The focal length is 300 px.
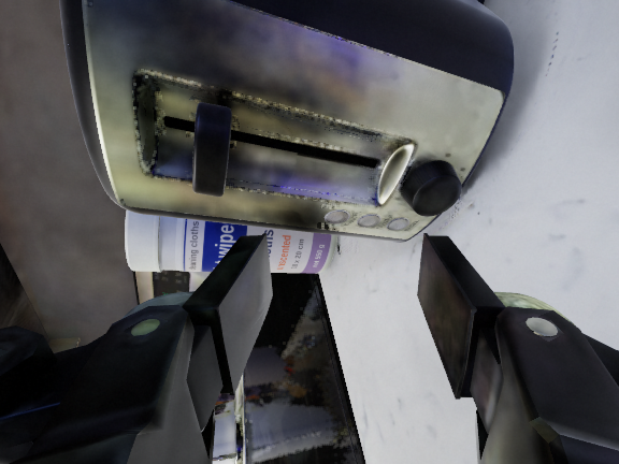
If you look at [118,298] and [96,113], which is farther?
[118,298]

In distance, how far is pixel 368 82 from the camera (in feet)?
0.384

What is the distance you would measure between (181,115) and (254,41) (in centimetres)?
4.1

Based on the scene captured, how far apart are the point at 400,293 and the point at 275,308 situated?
448 mm

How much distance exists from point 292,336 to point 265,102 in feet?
1.495

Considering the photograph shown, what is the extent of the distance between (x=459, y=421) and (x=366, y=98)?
18.6 cm

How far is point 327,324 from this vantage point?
373mm

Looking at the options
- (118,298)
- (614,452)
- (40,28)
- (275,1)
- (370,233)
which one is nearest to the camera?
(614,452)

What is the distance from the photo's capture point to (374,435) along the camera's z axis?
0.255m

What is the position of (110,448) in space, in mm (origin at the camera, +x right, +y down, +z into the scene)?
(-16, 18, 27)

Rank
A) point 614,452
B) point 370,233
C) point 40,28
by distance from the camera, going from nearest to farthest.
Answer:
point 614,452
point 370,233
point 40,28

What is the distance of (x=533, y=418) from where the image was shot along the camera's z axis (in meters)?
0.029

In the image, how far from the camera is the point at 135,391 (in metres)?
0.037

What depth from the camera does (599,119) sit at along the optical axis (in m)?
0.111

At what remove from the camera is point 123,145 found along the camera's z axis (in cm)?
11.8

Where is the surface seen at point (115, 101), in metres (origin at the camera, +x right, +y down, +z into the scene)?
(-0.062, -0.043, 0.107)

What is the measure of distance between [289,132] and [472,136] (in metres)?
0.088

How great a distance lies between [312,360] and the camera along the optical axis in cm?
41.6

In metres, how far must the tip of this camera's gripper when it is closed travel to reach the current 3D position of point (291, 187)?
0.065

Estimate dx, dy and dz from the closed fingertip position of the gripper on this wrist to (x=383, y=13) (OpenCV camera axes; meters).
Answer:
(0.017, -0.093, 0.019)

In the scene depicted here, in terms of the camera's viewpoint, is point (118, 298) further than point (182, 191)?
Yes

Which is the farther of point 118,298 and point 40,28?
point 118,298

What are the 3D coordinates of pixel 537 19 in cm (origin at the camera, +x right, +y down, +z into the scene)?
(11.6, -10.8, 13.9)

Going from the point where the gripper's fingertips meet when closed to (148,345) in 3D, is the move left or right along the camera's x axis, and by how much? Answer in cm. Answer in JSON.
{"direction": "left", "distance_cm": 3.4}

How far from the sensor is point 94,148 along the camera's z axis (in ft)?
0.401

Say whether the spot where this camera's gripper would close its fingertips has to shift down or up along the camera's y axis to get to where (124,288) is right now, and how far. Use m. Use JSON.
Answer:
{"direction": "down", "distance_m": 0.142}

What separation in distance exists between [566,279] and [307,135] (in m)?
0.130
